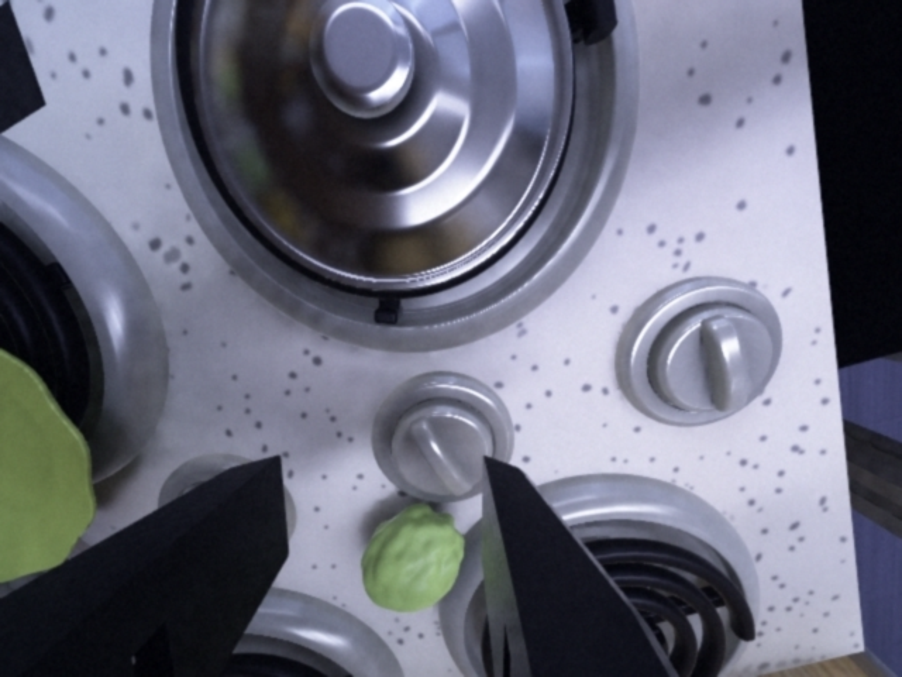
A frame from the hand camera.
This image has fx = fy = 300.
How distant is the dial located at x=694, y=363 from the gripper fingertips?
10.3 centimetres
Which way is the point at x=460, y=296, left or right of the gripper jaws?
right
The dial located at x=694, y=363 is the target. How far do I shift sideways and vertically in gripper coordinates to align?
9.4 centimetres right, 2.5 centimetres up
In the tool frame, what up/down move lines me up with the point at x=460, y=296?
4.7 centimetres up
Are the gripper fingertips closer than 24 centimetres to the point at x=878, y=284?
no
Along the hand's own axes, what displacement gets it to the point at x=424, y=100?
1.0 centimetres right, 8.7 centimetres up, 0.5 centimetres forward
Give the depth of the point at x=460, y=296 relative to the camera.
10.1 centimetres
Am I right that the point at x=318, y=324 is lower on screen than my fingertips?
no
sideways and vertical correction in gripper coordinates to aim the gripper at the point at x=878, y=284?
38.0 centimetres right, 5.6 centimetres up
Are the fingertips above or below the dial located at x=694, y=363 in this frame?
below
